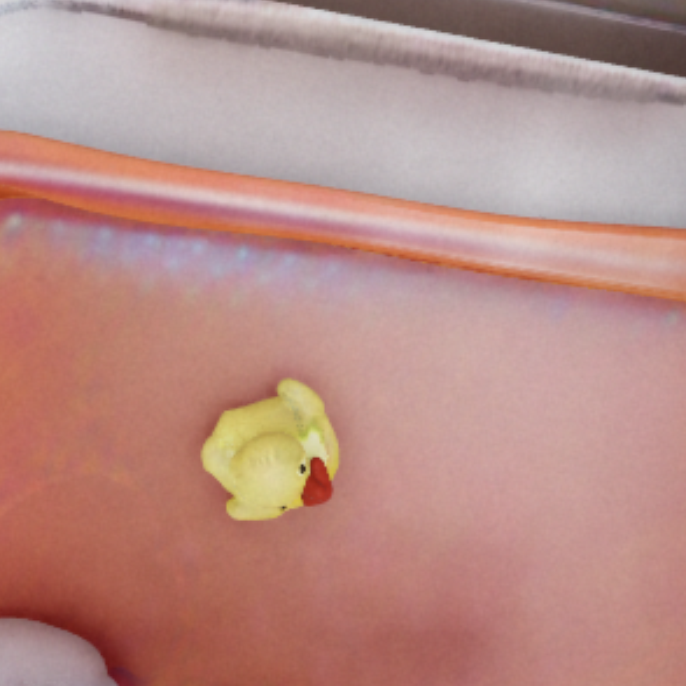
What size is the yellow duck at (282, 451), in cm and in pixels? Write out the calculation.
True size: about 2.9 cm
Opposite edges: (221, 484), (330, 427)
Size in the image = sqrt((330 - 221)^2 + (484 - 427)^2) = 123 px
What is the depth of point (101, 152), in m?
0.158
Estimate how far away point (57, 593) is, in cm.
18.3
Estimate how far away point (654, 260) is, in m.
0.161
